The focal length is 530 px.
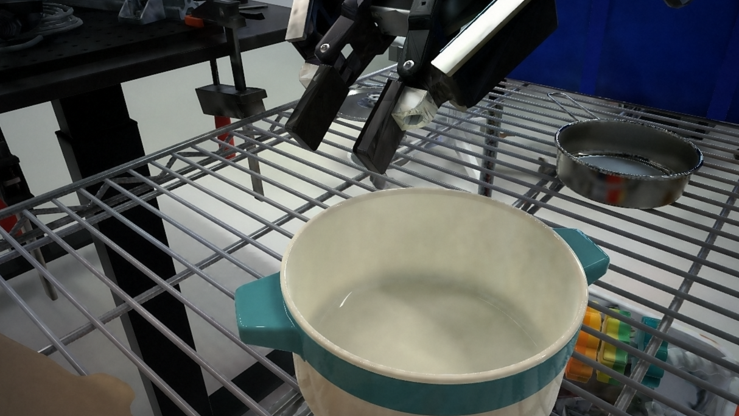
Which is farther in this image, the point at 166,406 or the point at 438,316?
the point at 166,406

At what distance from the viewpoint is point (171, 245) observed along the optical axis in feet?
5.104

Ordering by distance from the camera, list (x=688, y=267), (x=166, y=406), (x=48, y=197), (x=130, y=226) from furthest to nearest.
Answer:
1. (x=688, y=267)
2. (x=166, y=406)
3. (x=48, y=197)
4. (x=130, y=226)

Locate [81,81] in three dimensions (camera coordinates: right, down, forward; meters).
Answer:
(-0.281, -0.124, 0.516)

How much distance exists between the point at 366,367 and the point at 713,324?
4.578ft

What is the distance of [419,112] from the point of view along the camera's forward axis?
233 mm

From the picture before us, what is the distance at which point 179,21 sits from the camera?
666 mm

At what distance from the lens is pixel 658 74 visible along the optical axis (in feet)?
1.655

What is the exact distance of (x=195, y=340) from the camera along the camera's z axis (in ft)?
4.047

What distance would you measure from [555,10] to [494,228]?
0.340 ft

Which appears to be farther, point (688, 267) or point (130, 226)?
point (688, 267)

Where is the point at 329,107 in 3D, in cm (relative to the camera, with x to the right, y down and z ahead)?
(-2.0, -5.0, 26.3)

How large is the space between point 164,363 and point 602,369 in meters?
0.736

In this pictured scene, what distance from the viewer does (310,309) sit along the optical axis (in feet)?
0.865

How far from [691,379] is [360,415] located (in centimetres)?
16.1

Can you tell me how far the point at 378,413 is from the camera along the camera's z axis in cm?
18.7

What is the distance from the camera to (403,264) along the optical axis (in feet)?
0.970
